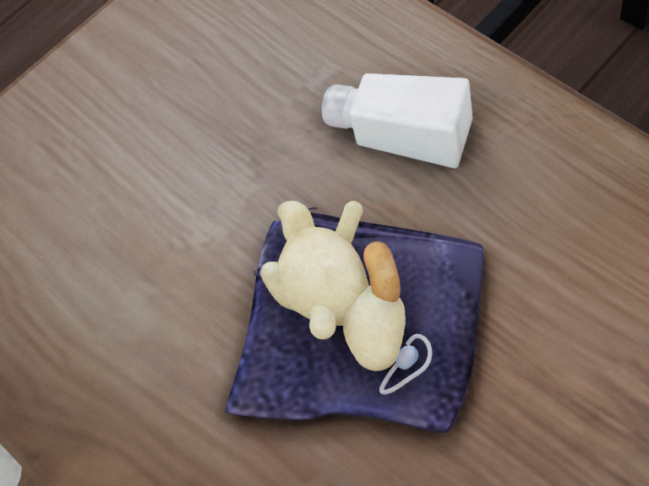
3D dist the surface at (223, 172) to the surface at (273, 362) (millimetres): 119
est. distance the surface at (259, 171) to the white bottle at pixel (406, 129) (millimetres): 83
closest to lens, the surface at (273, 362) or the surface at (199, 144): surface at (273, 362)
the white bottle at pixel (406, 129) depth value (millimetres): 557
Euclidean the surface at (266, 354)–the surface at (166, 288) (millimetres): 69
